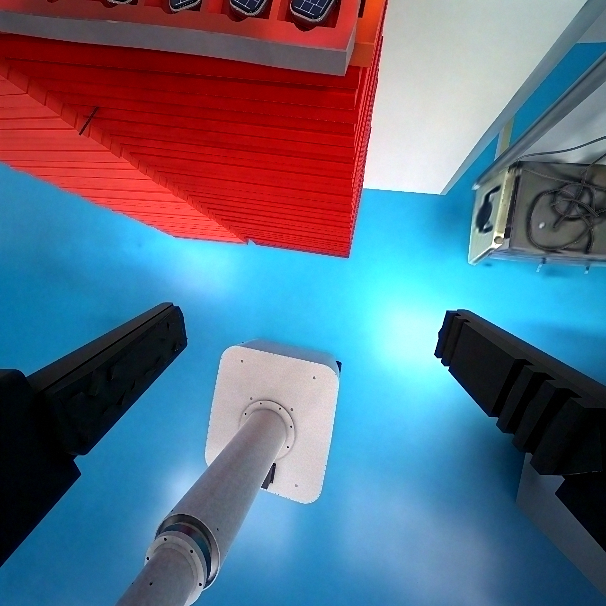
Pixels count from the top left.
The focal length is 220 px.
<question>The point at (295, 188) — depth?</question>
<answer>Roughly 56.8 centimeters.</answer>
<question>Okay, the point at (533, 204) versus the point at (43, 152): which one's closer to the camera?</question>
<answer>That would be the point at (43, 152).</answer>
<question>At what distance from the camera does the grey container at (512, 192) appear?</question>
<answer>Roughly 93.9 centimeters.</answer>
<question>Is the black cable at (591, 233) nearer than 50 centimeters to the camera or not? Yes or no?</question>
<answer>No.</answer>
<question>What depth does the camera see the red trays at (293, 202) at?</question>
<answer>Depth: 65.6 centimeters.</answer>
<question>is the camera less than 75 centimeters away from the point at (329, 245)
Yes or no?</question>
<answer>No.</answer>
